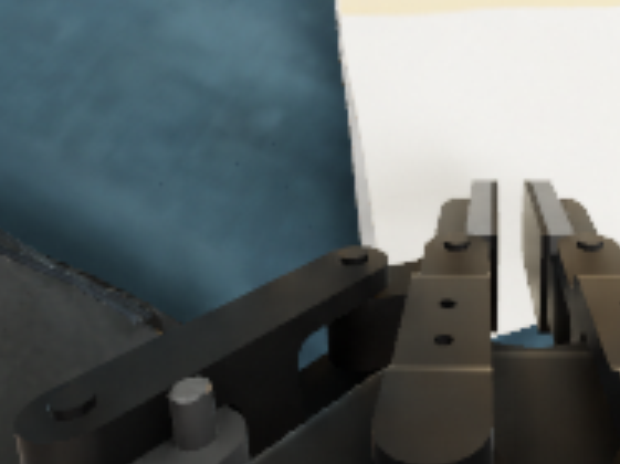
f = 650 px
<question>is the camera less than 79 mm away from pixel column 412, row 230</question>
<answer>no</answer>
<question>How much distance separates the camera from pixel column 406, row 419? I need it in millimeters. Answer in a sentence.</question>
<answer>The camera is 68 mm from pixel column 406, row 419.</answer>
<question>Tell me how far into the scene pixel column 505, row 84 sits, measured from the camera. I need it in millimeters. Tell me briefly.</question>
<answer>About 193 mm from the camera.</answer>
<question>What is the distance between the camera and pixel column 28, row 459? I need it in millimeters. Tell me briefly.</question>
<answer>88 mm.</answer>
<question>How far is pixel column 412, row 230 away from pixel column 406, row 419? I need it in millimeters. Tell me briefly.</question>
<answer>Best guess: 127 mm.</answer>
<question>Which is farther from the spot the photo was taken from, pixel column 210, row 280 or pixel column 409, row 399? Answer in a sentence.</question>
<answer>The farther one is pixel column 210, row 280.</answer>
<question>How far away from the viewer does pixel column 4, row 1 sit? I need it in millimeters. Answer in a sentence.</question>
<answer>It's about 221 mm away.</answer>
